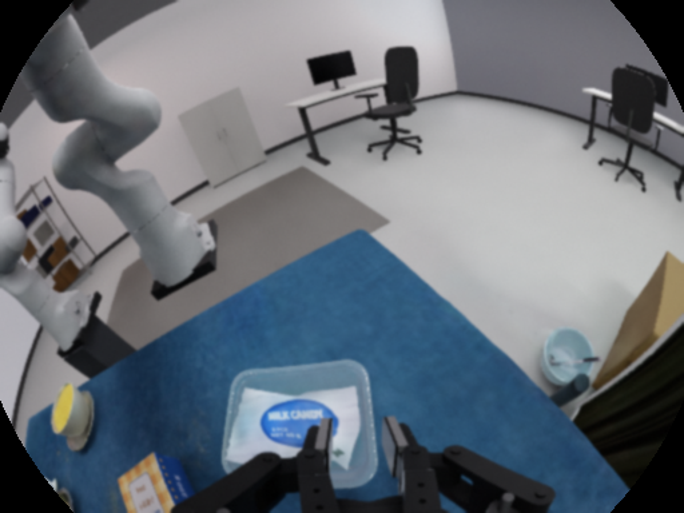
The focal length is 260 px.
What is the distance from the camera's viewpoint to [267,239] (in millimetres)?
1863

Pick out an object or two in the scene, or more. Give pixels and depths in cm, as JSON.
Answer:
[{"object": "round metal dish", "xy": [90, 397], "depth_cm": 27.9}, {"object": "dark cylinder", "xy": [581, 382], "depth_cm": 46.4}]

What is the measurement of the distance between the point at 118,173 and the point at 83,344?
19.93 inches

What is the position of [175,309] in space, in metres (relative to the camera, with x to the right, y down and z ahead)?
(-1.192, 0.378, 1.539)

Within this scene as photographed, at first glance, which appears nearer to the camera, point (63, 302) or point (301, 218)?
point (63, 302)

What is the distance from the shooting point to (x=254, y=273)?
1610mm

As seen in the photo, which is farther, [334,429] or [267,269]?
[267,269]

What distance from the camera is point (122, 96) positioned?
24.9cm

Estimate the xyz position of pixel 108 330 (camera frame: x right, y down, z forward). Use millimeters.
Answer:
(-751, 239, 555)

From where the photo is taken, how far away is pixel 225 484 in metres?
0.062

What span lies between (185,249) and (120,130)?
0.891 feet

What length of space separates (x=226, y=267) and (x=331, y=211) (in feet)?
2.943

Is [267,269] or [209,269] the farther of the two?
[267,269]

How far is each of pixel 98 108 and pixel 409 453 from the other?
52.6 cm

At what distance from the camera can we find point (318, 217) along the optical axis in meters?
1.915

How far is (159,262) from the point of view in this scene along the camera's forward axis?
429mm

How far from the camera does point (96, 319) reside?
51.8 centimetres

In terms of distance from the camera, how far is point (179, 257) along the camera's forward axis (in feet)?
1.471
